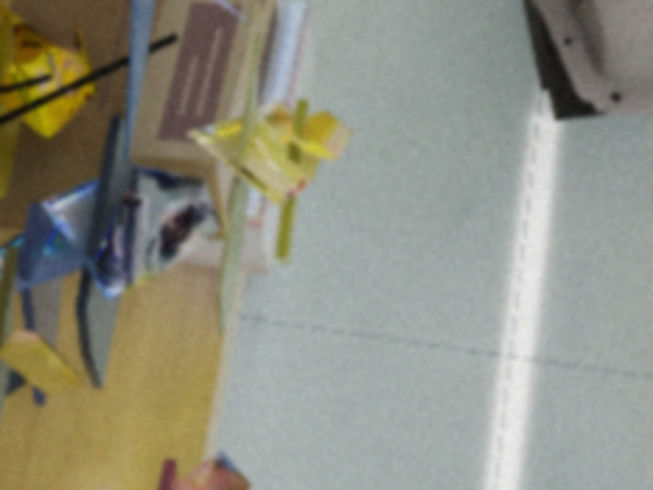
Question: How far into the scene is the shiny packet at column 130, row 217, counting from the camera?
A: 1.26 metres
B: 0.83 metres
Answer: A

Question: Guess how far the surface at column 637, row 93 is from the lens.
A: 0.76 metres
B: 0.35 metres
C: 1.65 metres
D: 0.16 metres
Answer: C

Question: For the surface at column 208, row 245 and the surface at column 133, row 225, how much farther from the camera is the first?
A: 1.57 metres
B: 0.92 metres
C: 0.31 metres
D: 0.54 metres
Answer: C

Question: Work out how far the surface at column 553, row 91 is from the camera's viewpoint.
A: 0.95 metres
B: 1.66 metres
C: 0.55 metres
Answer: B

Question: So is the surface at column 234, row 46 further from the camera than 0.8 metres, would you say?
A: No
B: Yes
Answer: B

